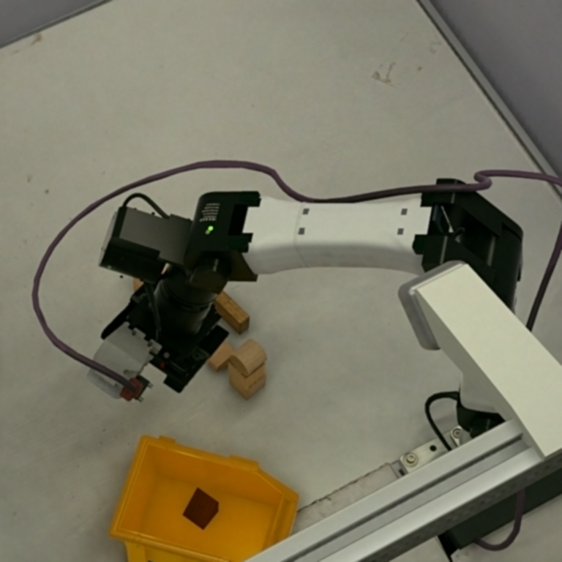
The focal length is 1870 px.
what depth is the wood cube at pixel <244, 392> at
[cm] -> About 210 centimeters
Along the viewing direction, how far away is the dark red block at pixel <195, 508>, in cm? -> About 204 centimeters
How far is the tilted pale wooden cylinder at pixel <249, 350> from me, looking through this camera, in cm? -> About 204 centimeters
Straight-line distance, the spot at <250, 495> to the wood cube at pixel <244, 392>, in cm? -> About 12 centimeters
Quick one: depth of the spot at <246, 459>, in cm? -> About 200 centimeters
If you measured straight from the spot at <210, 513> to the tilted pale wooden cylinder at pixel <249, 350> with a ruler, what would you get, in cm? -> About 18 centimeters
I'd like to know the distance between the dark red block at pixel <195, 508> and the spot at <559, 537>. [cm] -> About 40 centimeters
For the log: distance between the spot at <246, 459> and the spot at <393, 317>, in cm? -> About 28 centimeters
